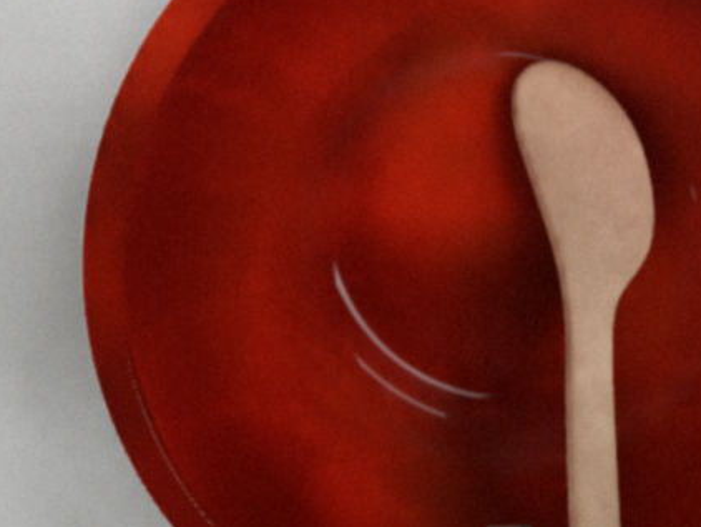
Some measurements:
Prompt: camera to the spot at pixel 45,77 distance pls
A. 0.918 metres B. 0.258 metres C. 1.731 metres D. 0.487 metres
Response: B

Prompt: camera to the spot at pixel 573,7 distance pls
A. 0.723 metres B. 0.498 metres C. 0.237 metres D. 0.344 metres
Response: C

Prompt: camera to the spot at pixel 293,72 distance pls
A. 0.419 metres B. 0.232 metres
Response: B

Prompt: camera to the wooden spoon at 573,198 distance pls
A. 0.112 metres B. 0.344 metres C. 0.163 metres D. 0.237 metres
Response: D

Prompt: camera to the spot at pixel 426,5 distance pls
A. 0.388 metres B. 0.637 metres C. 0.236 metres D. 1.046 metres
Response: C

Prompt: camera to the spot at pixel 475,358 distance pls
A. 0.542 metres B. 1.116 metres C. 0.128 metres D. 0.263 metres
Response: D

